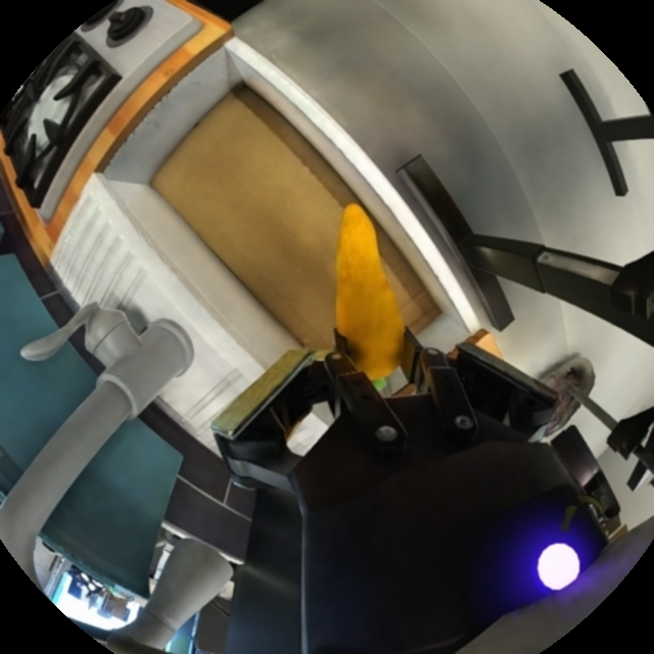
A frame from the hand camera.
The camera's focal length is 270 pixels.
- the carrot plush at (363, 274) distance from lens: 145 millimeters
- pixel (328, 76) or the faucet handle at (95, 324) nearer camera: The faucet handle at (95, 324)
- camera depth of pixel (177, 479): 179 millimeters
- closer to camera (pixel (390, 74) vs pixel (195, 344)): Pixel (195, 344)
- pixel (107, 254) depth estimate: 163 millimeters
